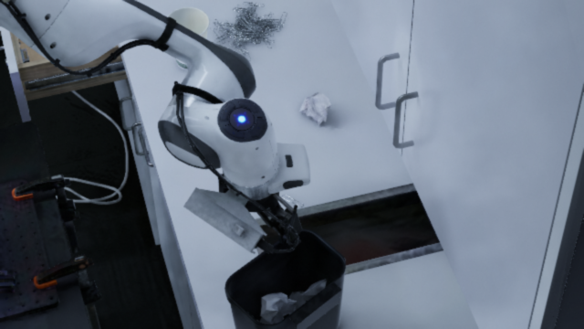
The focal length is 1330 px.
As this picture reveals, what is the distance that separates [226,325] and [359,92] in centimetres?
59.7

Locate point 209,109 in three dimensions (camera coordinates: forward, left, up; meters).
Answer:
(1.915, 0.119, 0.079)

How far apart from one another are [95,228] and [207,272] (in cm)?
119.1

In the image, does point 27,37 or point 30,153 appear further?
point 30,153

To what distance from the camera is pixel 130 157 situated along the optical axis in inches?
143.98

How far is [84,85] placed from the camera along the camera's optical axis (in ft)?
9.511

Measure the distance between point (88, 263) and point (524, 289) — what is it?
42.77 inches

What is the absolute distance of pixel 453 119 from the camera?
164.9cm

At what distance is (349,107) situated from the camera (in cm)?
262.1

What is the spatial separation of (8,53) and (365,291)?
97.2 centimetres

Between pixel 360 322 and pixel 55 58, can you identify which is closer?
pixel 55 58

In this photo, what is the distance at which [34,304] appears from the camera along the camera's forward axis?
2384 mm

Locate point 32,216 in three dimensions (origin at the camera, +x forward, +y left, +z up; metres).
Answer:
(2.511, 0.489, -0.097)

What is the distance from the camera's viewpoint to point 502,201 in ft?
5.048

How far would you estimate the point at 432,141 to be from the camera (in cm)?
176.5

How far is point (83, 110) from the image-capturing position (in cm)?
377.2

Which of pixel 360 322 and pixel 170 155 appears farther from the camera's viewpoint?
pixel 170 155
